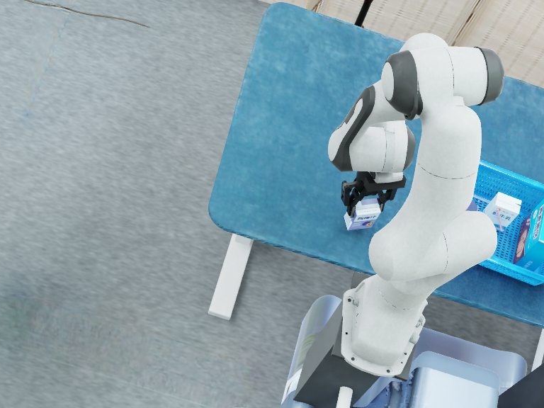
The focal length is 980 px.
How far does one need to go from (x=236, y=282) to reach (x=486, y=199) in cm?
90.2

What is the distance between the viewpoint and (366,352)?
205.3 cm

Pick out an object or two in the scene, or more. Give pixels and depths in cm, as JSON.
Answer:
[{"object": "white milk carton", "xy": [500, 207], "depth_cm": 240.6}]

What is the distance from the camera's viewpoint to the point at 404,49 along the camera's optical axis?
1803 mm

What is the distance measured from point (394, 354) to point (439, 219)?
410mm

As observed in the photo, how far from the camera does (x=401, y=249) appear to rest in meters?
1.784

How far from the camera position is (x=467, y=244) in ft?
5.980

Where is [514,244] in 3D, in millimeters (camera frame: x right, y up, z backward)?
(617, -102, -2487)

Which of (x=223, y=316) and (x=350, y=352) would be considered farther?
(x=223, y=316)

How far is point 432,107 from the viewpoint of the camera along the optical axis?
5.541 feet

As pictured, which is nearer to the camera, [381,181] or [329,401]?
[381,181]

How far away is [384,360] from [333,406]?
544mm

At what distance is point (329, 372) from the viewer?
7.782ft

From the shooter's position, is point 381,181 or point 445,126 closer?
point 445,126

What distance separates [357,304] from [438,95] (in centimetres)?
58.8

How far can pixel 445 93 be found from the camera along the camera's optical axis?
1.688 metres

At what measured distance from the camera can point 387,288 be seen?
1.977 m

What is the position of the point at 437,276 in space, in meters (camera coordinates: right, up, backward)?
(0.321, -0.141, -1.904)
